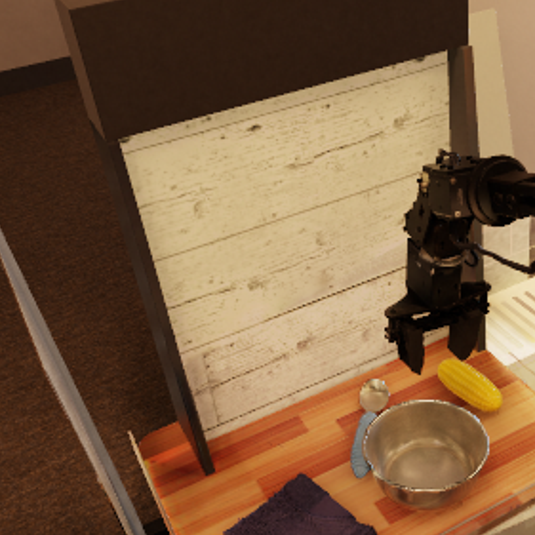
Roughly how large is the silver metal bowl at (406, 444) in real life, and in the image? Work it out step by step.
True span ≈ 11.5 cm
Edge pixels: (384, 410), (468, 493)
Span in pixels = sqrt((468 - 384)^2 + (493 - 410)^2) = 118 px
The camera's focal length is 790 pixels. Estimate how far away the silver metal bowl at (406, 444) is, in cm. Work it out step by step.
Depth = focal length * true span / span in pixels = 790 * 11.5 / 118 = 77.0 cm
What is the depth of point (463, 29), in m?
0.729
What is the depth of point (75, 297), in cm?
201.3
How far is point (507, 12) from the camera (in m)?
1.567
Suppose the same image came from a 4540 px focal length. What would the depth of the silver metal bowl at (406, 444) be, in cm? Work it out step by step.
Depth = focal length * true span / span in pixels = 4540 * 11.5 / 118 = 442.5 cm
